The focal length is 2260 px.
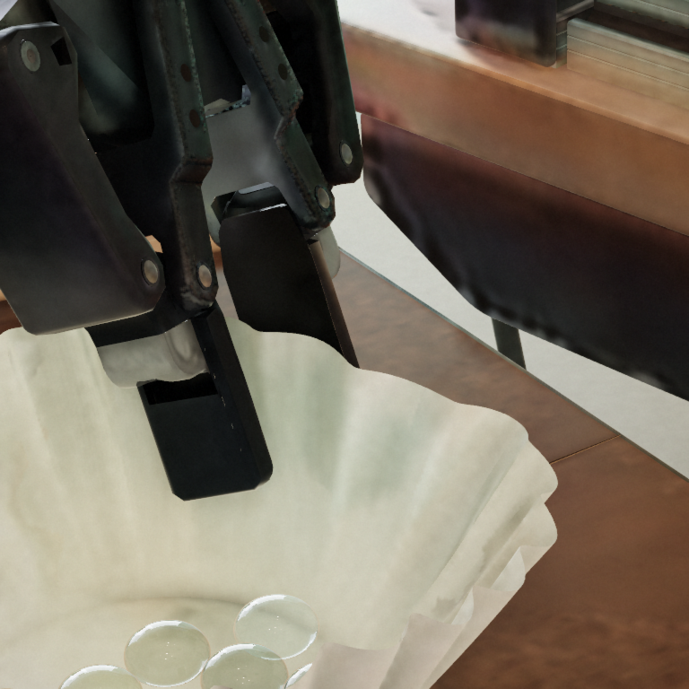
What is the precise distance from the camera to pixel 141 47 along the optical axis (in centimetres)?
43.4

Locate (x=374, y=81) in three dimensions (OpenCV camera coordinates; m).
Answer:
(0.009, -0.083, 0.708)

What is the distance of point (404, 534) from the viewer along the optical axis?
474mm

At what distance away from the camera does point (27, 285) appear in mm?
420

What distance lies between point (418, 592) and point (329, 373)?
4.9 centimetres

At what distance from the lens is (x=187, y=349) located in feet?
1.437

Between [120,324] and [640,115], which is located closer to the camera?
[120,324]

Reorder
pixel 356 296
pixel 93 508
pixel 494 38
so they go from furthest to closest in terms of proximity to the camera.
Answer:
pixel 494 38, pixel 356 296, pixel 93 508

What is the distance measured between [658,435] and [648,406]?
4.9 centimetres

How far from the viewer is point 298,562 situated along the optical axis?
486 millimetres

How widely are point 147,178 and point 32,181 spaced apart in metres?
0.035

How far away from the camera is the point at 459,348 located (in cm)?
59.2

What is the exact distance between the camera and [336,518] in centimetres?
47.9

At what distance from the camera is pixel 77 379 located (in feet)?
1.652

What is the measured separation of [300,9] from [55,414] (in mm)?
105

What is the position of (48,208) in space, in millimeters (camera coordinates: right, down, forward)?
(-53, -25, 407)

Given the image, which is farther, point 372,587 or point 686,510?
point 686,510
